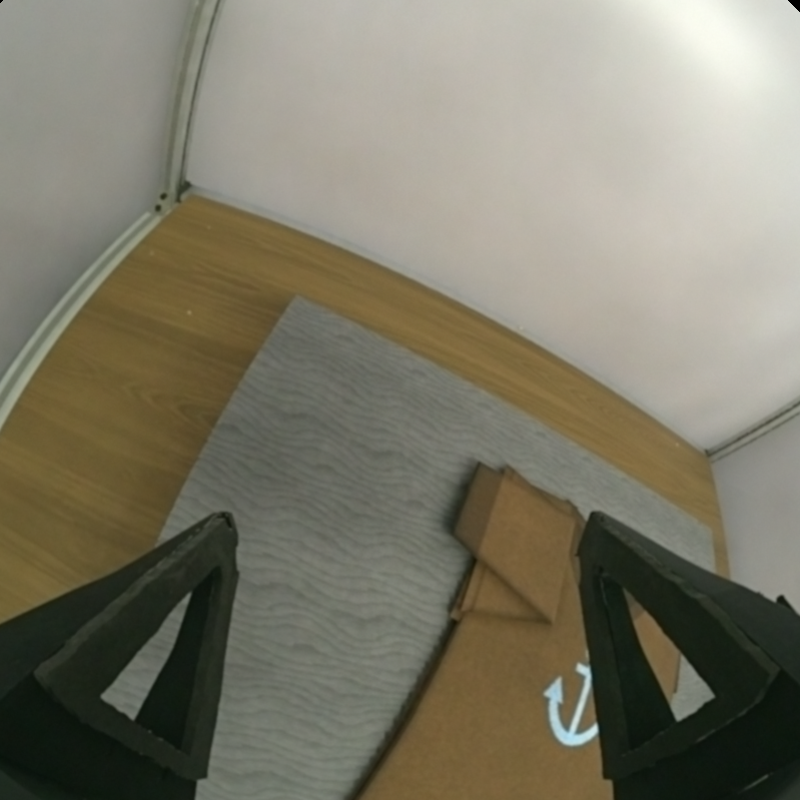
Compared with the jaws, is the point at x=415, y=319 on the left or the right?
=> Right
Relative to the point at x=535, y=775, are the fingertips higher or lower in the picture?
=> Higher
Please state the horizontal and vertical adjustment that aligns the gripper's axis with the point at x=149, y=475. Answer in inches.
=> Left 7.6 in, down 3.8 in
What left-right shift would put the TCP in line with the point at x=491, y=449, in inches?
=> Right 2.7 in
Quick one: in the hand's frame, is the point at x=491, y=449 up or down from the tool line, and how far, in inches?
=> Down 4.1 in
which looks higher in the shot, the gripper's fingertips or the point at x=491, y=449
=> The point at x=491, y=449
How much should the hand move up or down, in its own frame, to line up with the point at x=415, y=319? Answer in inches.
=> Down 2.4 in
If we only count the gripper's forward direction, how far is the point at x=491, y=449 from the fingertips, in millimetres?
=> 189 mm
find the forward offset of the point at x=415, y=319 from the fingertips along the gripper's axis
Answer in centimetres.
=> 39.9 cm
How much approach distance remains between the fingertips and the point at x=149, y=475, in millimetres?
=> 135 mm
